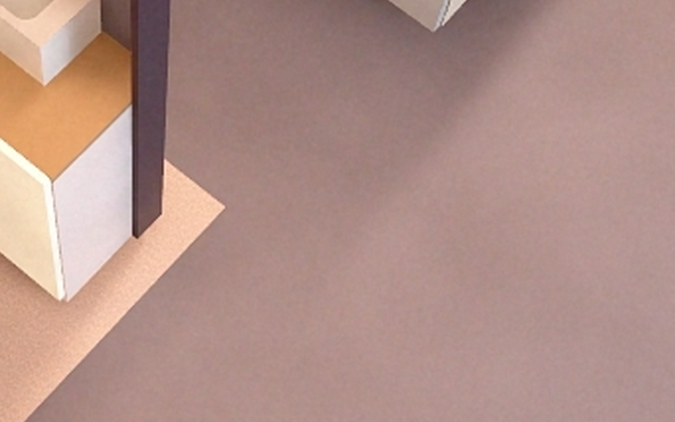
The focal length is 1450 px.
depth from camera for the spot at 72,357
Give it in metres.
2.16 meters
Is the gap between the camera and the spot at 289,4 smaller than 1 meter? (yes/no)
no
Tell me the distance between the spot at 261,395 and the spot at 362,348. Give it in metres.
0.17 meters
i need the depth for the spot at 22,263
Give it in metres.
2.14 meters
